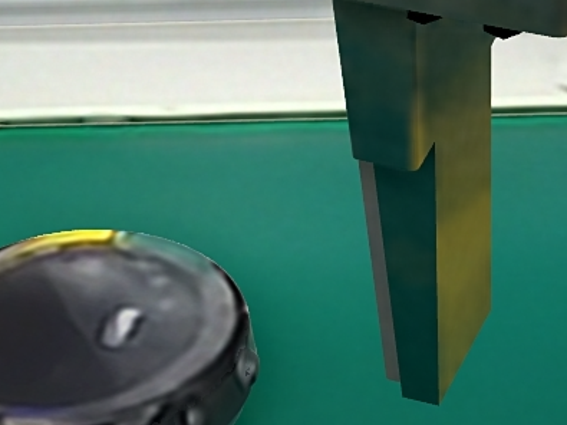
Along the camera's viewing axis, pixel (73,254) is 43.4 cm out.
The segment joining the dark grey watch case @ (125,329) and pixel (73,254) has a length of 1.9 cm.
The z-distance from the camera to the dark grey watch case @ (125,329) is 42.0 cm.
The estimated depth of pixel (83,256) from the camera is 43.4 cm.
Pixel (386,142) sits 31.1 cm from the camera.
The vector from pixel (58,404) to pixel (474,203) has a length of 9.2 cm.
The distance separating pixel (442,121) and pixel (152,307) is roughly 11.4 cm.
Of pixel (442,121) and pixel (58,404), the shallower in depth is pixel (442,121).
